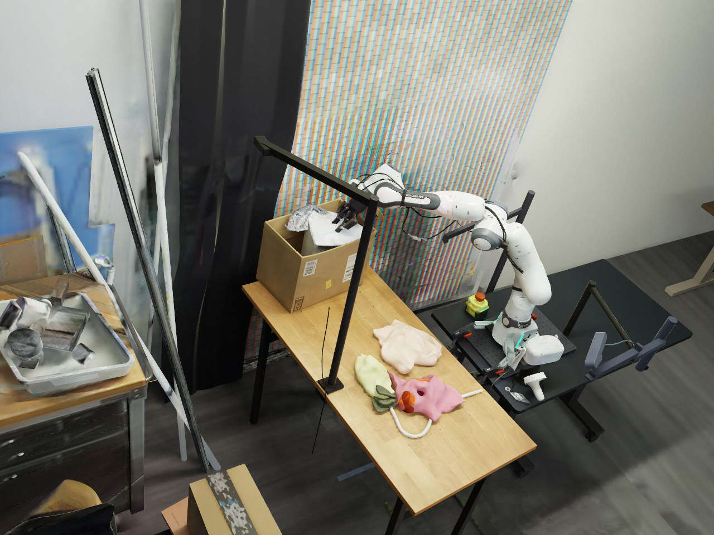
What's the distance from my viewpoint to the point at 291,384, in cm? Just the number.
384

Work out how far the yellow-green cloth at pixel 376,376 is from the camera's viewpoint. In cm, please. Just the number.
274

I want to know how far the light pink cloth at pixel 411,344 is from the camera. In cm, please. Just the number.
288

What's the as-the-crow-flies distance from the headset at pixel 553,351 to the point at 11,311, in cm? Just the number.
199

